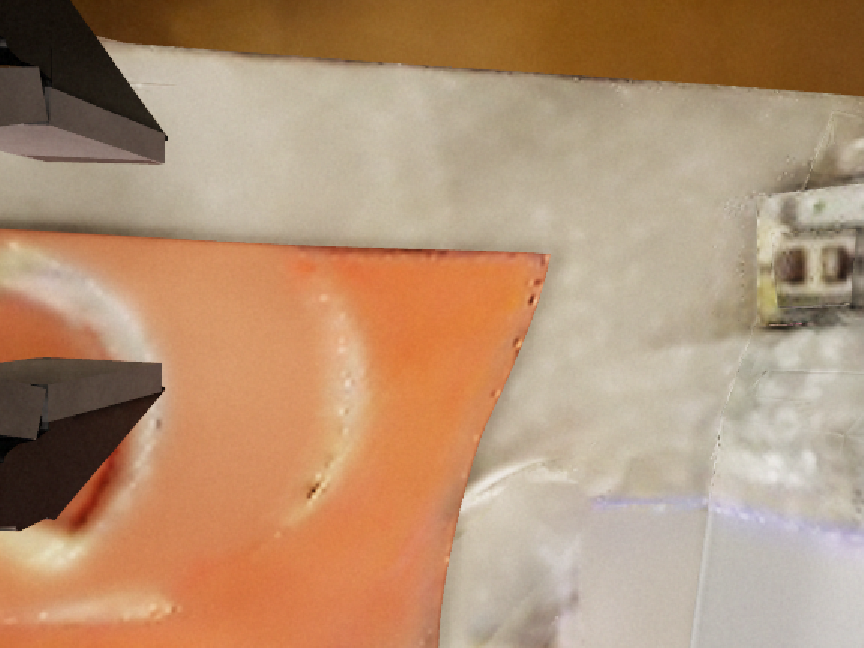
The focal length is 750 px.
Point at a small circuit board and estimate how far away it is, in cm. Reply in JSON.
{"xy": [833, 249], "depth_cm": 22.5}
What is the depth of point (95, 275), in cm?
19.7
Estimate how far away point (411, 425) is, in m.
0.22
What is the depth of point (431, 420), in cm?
21.9
